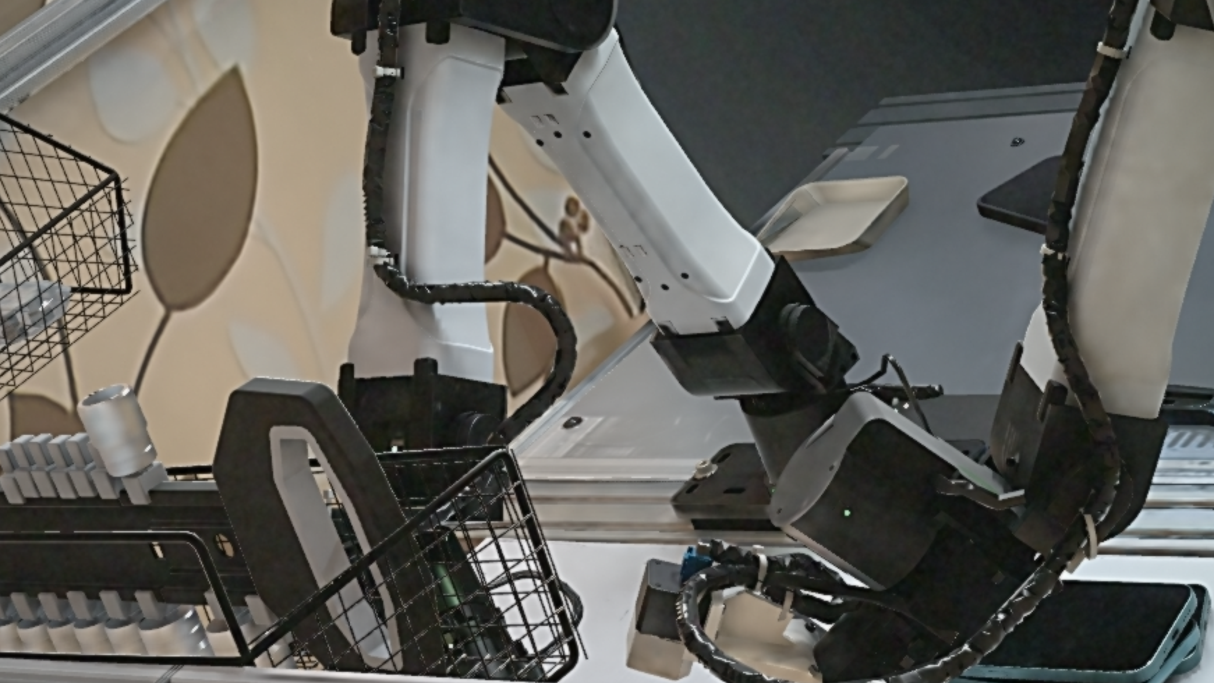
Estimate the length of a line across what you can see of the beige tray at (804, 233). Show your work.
True size ≈ 10.1 cm
Opposite edges: (764, 227), (905, 208)
Size in the image = √((905 - 764)² + (227 - 208)²) = 142 px
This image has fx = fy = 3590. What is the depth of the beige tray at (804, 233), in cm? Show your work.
Distance = focal length · true size / size in the image = 3590 · 10.1 / 142 = 255.3 cm
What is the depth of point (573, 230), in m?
2.41
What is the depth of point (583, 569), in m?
2.17
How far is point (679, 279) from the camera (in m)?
1.99
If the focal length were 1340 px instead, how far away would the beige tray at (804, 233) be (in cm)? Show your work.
Distance = focal length · true size / size in the image = 1340 · 10.1 / 142 = 95.3 cm
